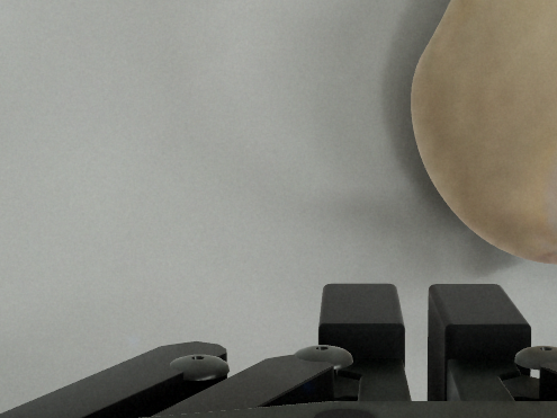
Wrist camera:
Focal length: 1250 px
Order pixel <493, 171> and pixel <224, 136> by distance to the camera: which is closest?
Going with pixel <493, 171>.
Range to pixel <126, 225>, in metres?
Somewhere near 0.218 m.
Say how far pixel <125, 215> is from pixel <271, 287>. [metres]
Straight line: 0.028 m.
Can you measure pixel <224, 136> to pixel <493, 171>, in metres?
About 0.058 m, straight-line.
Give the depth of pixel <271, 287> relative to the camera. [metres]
0.219 m from the camera.
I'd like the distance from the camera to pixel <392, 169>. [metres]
Roughly 0.227 m from the viewpoint.
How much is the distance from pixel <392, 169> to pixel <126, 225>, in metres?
Roughly 0.049 m in a straight line.
